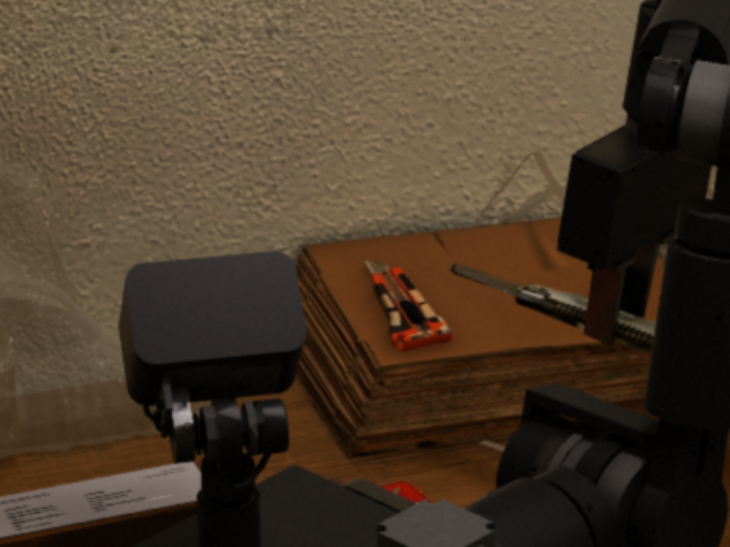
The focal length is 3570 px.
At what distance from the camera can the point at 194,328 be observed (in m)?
2.201

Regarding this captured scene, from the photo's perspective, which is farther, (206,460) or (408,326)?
(408,326)

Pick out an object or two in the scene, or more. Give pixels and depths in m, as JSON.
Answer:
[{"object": "silver utility knife", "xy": [557, 304], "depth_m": 2.837}]

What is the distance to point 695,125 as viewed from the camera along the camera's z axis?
241.3 cm

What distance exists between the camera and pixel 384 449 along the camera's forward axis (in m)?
3.053

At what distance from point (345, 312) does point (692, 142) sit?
0.725 metres

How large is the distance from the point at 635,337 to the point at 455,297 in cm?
34.7

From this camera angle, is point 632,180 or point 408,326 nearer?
point 632,180

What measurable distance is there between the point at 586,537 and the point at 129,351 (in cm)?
40.9

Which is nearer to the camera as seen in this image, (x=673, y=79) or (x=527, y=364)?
(x=673, y=79)

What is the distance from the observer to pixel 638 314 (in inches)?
111.61

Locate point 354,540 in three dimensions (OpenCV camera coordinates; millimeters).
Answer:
(-7, 173, 2315)

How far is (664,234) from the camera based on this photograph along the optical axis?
2.804 metres

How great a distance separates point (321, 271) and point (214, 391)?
941 mm

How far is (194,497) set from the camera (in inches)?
106.73

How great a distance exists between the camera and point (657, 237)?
9.126 ft

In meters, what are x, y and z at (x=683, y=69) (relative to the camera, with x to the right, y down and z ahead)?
(0.219, -0.140, 2.454)

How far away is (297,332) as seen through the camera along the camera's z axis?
7.243ft
